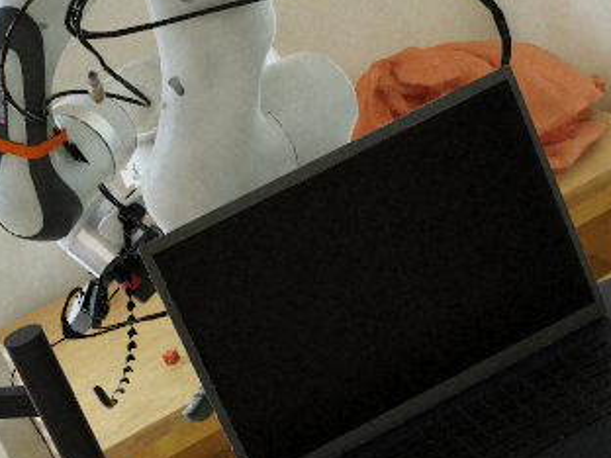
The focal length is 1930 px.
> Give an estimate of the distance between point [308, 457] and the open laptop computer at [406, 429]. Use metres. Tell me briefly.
Going straight from point [308, 457] to the open laptop computer at [406, 429] covers 0.09 metres.
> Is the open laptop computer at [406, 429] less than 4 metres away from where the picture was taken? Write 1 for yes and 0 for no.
1
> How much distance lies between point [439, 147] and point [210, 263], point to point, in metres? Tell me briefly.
A string stretched from point [439, 147] to point [210, 263] would measure 0.22 metres.
